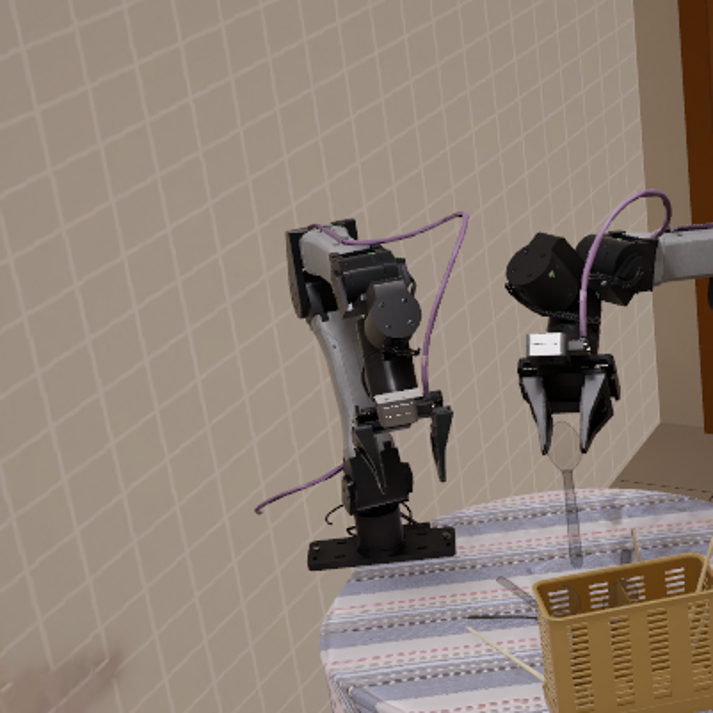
Question: depth of the tan plastic utensil basket at (637, 690)
Answer: Somewhere near 1.80 meters.

Question: Given the spot at (386, 464) and the spot at (587, 363), return the one farther from the camera.
Answer: My answer is the spot at (386, 464).

Question: So is the spot at (312, 566) further from the camera than 0.97 meters, would you say?
Answer: yes

